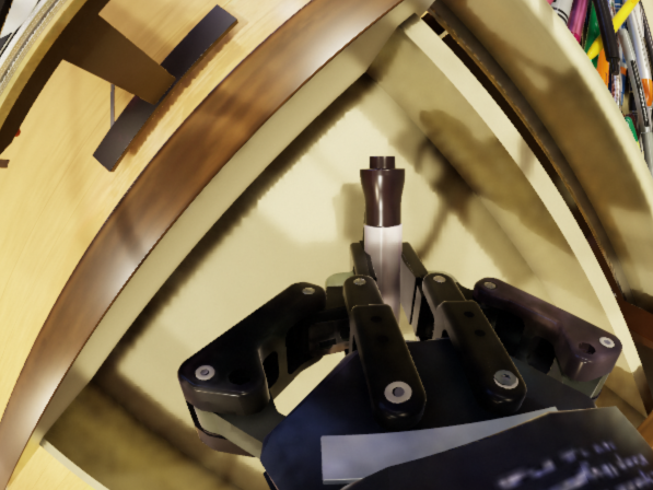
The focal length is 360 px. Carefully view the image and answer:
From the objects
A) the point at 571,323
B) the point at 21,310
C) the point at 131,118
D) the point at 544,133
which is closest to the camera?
the point at 571,323

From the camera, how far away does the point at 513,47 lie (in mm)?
146

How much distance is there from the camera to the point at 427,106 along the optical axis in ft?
0.53

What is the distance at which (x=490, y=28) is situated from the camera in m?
0.15

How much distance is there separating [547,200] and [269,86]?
12.5 cm

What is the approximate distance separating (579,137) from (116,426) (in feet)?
1.14

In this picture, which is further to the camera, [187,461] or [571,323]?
[187,461]

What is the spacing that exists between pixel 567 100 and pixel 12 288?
181.2 cm

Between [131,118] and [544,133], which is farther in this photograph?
[131,118]

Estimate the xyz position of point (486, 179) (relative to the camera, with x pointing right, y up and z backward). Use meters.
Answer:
(0.084, 0.035, -0.174)

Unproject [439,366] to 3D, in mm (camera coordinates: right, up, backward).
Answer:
(29, -31, -85)

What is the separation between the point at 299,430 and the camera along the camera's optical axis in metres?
0.07

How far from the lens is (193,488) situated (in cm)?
20.7

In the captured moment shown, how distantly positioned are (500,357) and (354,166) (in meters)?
0.14

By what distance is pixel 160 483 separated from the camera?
18.9 cm

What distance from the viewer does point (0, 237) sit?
42.78 inches

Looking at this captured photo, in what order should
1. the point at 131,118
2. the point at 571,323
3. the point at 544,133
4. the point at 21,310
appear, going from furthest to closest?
the point at 21,310 > the point at 131,118 > the point at 544,133 > the point at 571,323

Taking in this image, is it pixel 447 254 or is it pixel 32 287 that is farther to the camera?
pixel 32 287

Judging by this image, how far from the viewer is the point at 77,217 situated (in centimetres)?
110.6

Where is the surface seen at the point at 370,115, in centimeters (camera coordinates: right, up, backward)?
(2.4, 7.3, -19.2)

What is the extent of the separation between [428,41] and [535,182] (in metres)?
0.07

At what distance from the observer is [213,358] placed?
3.36 inches

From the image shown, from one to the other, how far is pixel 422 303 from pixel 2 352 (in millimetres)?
2005
